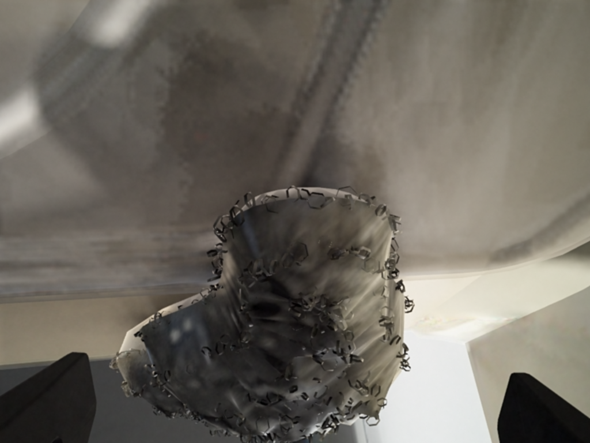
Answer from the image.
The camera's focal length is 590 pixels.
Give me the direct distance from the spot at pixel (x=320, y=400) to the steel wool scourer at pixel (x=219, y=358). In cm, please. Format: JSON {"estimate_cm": 2.5}
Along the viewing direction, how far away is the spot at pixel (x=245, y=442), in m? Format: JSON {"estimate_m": 0.141}
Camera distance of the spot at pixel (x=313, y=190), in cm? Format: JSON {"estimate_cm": 10.3}
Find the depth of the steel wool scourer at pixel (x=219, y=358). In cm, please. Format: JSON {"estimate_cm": 13.5}
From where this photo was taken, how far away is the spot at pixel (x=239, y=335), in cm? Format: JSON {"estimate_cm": 12.2}
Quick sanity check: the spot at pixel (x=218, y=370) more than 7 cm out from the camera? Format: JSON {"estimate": true}
